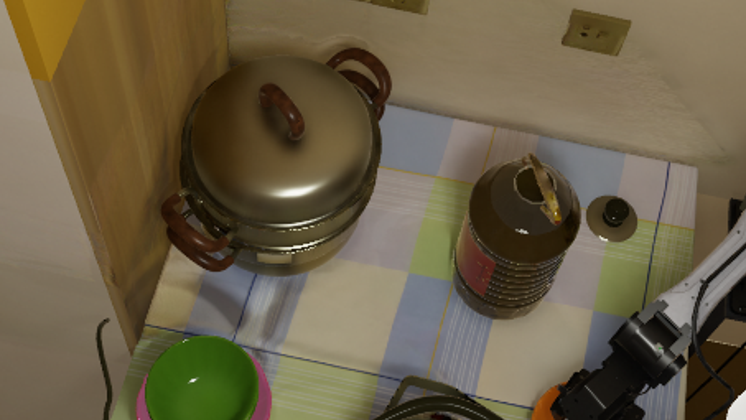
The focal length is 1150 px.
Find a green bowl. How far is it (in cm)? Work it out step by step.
Position in the image: (223, 392)
Endpoints: (145, 389), (258, 389)
Size in the image = 258 − 145 = 113 px
Physical size ≈ 14.9 cm
Distance = focal length × physical size / size in the image = 1150 × 14.9 / 113 = 151.6 cm
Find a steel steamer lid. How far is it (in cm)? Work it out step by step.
Position in the image: (267, 119)
Endpoints: (188, 140), (375, 140)
Size in the image = 375 − 188 = 187 px
Physical size ≈ 25.6 cm
Distance = focal length × physical size / size in the image = 1150 × 25.6 / 187 = 157.4 cm
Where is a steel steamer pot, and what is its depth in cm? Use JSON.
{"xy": [282, 259], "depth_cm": 165.8}
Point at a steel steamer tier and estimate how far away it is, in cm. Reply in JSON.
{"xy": [305, 234], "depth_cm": 160.1}
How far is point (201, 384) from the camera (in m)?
1.614
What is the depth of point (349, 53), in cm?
172.0
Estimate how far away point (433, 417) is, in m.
1.486
